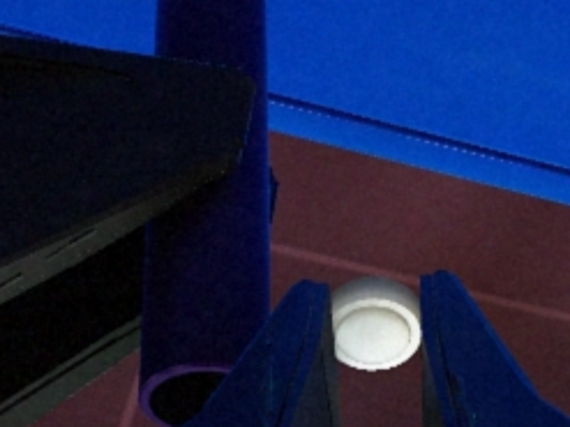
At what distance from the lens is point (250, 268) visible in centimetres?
16.5

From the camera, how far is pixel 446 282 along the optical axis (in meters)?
0.140

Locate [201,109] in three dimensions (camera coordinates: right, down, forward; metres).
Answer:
(-0.008, -0.011, 0.171)

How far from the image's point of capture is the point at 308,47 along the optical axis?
12.56 inches

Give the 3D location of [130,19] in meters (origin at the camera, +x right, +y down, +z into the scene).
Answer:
(-0.029, -0.037, 0.319)

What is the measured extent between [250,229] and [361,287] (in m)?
0.023

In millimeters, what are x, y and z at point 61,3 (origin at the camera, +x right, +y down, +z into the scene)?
(-42, -40, 318)

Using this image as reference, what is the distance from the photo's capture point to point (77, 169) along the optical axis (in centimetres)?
16.6

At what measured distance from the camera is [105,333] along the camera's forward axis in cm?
17.5

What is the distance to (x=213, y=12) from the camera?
7.28 inches

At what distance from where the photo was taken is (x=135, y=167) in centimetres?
16.6

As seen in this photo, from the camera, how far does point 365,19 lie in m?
0.311

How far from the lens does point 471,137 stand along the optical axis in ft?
1.096

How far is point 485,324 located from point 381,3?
186 millimetres
